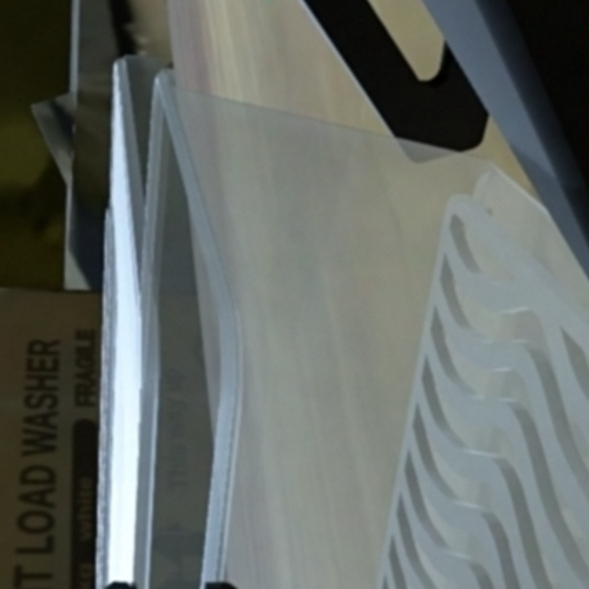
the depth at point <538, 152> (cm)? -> Approximately 8.0 cm.
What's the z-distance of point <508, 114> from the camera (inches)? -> 3.2 in.
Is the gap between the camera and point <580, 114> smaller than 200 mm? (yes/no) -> Yes.
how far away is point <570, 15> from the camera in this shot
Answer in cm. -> Depth: 6.6 cm.
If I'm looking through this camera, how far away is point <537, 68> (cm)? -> Its depth is about 6.9 cm.
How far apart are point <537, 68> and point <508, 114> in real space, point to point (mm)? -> It comes to 11 mm.
